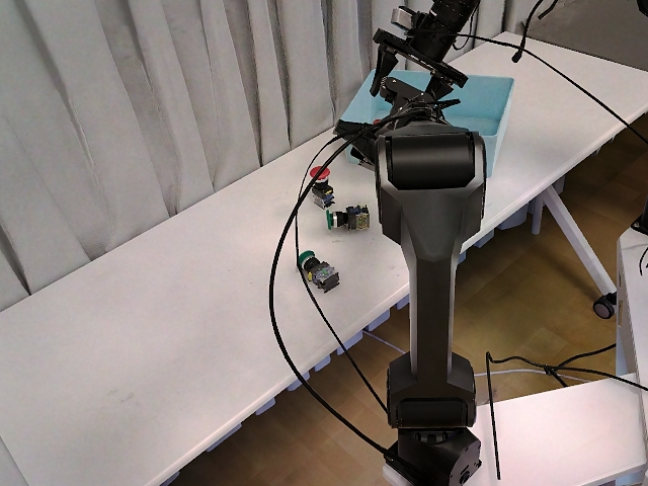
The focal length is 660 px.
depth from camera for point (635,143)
Approx. 2.554 m.

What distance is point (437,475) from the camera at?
Approx. 0.757 m.

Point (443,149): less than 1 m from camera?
Yes.

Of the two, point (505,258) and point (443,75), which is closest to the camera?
Point (443,75).

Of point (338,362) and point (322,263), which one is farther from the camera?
Point (338,362).

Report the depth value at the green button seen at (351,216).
Approx. 1.200 m.

